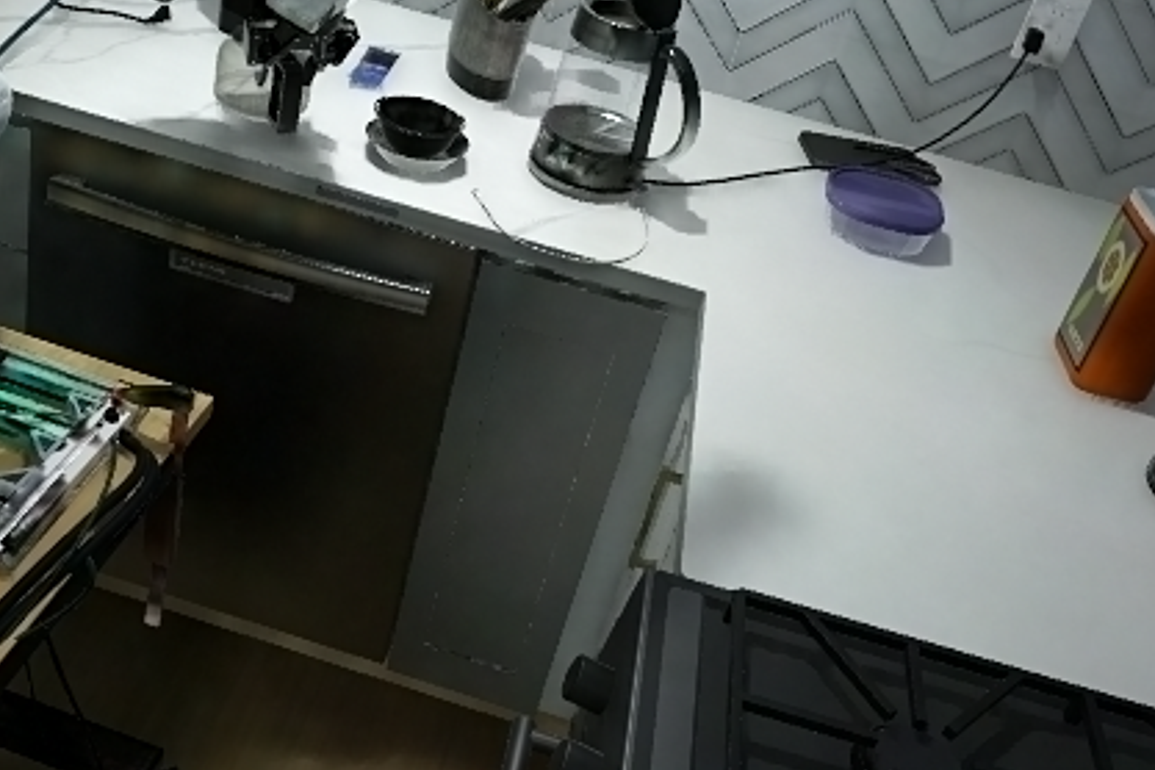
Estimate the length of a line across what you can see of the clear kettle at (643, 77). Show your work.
Actual span ≈ 18.1 cm
Edge pixels: (562, 54), (700, 94)
Span in the image = √((700 − 562)² + (94 − 54)²) = 144 px
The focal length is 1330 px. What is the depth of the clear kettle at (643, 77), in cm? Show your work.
Depth = focal length × actual span / span in the image = 1330 × 18.1 / 144 = 167.2 cm
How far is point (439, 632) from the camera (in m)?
1.98
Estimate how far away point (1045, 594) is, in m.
1.23
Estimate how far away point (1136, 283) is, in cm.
147.2
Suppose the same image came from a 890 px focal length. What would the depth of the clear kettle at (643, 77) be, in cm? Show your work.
Depth = focal length × actual span / span in the image = 890 × 18.1 / 144 = 111.9 cm
